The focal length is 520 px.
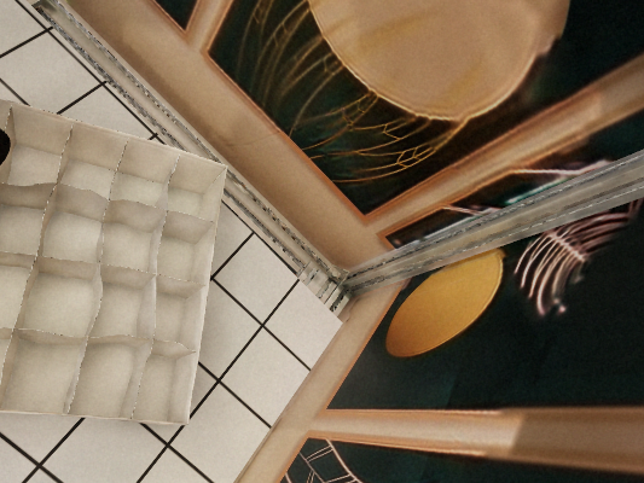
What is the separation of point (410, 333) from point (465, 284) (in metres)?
0.087

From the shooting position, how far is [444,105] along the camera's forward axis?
0.553 meters

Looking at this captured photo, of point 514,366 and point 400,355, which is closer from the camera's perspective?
point 514,366

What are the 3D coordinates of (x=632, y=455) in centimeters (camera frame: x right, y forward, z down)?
(17.5, 29.5, 12.1)

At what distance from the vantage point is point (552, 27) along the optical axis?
1.447ft

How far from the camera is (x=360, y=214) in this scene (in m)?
0.759

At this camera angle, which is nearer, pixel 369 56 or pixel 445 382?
pixel 445 382

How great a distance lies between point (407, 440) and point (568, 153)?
0.316 m

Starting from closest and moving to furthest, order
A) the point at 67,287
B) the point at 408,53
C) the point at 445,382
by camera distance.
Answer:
1. the point at 445,382
2. the point at 408,53
3. the point at 67,287

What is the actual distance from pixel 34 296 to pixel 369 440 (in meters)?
0.424

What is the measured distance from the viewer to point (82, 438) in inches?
23.49

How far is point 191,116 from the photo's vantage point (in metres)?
0.822

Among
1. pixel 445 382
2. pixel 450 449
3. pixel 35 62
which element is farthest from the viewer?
pixel 35 62

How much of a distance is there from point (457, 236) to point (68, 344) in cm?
48.0

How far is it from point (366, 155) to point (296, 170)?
141 millimetres

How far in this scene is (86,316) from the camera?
63.3 cm

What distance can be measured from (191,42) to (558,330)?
22.67 inches

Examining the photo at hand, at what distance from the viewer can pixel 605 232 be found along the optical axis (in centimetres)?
47.4

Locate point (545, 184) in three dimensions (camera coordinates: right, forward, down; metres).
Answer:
(0.236, 0.552, -0.061)

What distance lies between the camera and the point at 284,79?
0.653 meters

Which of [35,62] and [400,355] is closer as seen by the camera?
[400,355]

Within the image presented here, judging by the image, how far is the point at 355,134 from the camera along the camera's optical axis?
0.653 metres

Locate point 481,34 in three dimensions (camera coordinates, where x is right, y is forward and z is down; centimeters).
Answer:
(14.6, 47.8, -19.0)
